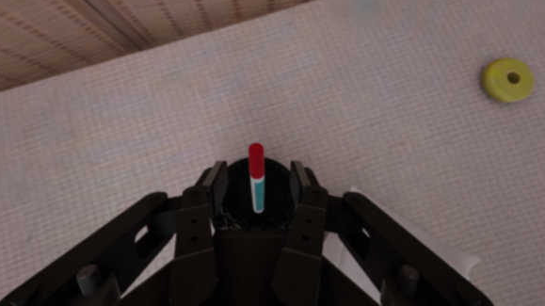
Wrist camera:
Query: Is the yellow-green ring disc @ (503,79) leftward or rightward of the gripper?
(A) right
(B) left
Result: A
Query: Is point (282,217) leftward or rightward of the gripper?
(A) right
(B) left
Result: A
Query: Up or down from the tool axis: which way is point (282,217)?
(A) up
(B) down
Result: B
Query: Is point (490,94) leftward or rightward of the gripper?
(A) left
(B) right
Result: B
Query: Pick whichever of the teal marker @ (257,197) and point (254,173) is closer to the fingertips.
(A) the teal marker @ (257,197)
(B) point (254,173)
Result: B
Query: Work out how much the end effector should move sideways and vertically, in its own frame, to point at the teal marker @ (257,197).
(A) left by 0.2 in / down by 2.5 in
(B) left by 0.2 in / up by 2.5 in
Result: A
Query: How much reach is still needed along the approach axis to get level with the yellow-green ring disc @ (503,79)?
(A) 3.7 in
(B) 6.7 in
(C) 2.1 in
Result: B
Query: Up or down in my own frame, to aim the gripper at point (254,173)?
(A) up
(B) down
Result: B
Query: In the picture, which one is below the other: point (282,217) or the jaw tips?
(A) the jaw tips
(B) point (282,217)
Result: B
